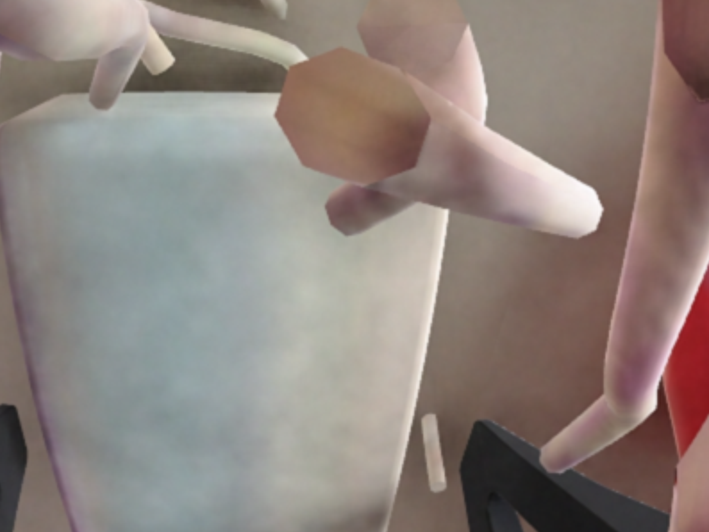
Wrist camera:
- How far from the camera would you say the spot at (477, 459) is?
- I'd say 0.108m.
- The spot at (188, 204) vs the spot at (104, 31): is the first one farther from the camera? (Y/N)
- Y
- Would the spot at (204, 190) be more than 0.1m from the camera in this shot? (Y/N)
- N
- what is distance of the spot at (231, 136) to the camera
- It's roughly 0.068m from the lens.
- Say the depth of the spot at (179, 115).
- 0.069m, roughly.
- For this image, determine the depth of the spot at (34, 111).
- About 0.071m.
